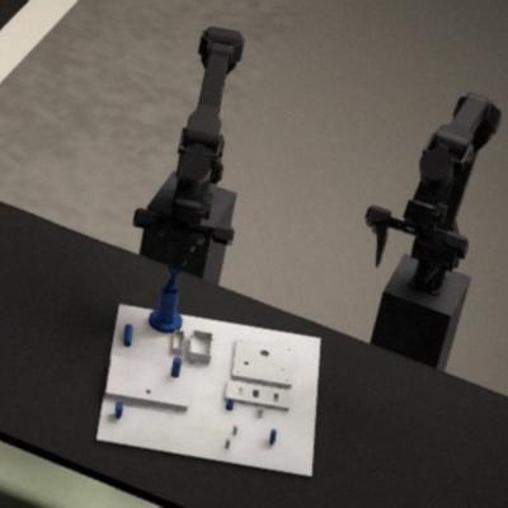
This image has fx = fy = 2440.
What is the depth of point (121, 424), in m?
4.338
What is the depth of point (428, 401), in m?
4.502
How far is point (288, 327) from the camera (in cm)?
462.2
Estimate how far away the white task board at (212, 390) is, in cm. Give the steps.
Actual size: about 38.3 cm
Edges: (108, 373), (316, 408)
Apparent size = sqrt((316 - 108)^2 + (408 - 373)^2) = 211 px
Distance = focal length * actual size / apparent size = 2440 * 38.3 / 211 = 442.9 cm
